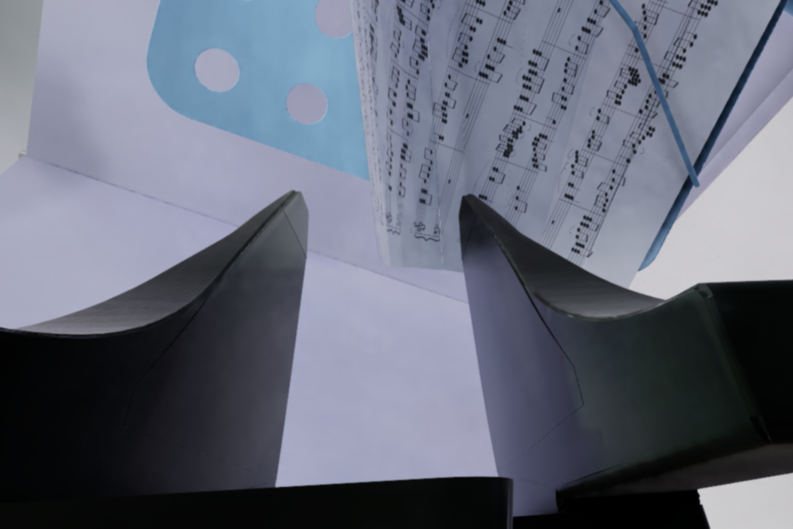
What's the sideways correction so the jaws line up with the spot at (610, 116)?
right 0.115 m
How far off are the gripper fingertips from the spot at (190, 0)?
0.158 m
Along the gripper's forward direction, how far do the fingertips have left to the spot at (610, 116)?
0.104 m
